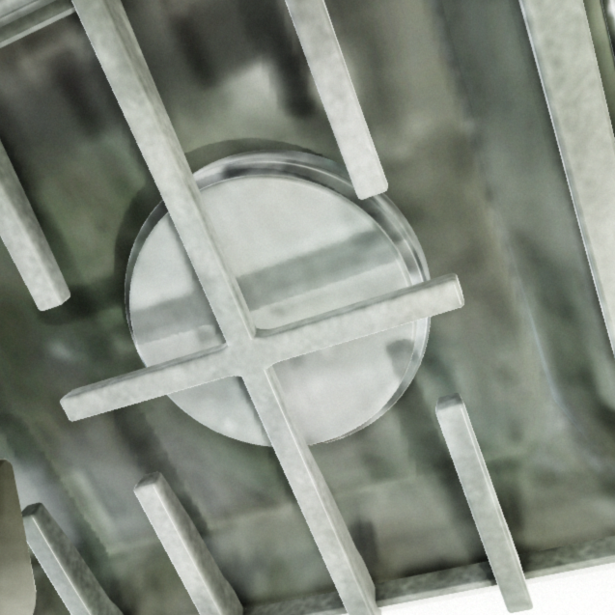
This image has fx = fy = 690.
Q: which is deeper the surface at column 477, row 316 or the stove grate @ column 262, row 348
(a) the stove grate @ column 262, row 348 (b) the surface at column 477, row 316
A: b
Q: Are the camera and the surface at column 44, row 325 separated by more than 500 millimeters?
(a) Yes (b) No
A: b
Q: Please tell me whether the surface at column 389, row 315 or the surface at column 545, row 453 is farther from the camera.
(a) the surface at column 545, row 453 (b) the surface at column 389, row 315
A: a
